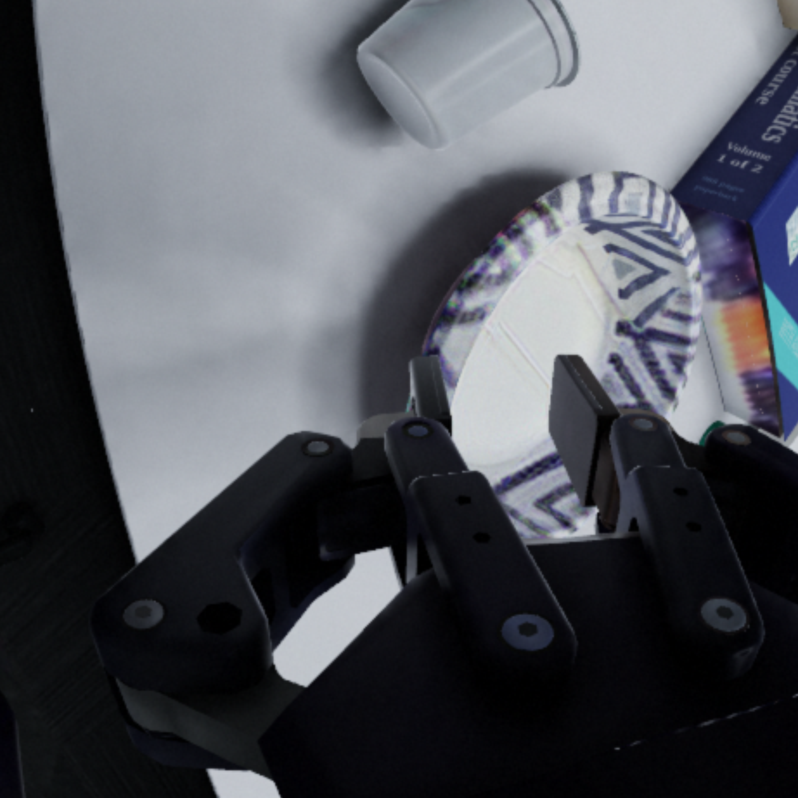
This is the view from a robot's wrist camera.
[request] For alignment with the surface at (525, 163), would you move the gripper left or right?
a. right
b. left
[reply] a
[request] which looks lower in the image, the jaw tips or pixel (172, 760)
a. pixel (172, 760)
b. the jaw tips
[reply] a
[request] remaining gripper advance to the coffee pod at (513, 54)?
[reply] 2.4 cm
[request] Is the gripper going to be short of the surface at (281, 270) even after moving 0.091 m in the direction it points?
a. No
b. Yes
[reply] a
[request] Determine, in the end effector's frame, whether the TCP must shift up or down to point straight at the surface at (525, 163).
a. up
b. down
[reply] a
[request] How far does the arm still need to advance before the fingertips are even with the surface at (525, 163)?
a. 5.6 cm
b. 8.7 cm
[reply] b
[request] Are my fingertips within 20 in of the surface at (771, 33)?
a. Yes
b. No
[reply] a
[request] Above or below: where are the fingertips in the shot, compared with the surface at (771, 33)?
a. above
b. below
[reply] b
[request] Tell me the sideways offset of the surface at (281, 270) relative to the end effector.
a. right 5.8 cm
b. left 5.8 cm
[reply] b
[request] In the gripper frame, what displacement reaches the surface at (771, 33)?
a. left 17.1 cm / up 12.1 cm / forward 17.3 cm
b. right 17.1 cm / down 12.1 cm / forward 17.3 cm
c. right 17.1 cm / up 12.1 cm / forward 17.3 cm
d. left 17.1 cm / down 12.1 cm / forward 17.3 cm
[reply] c
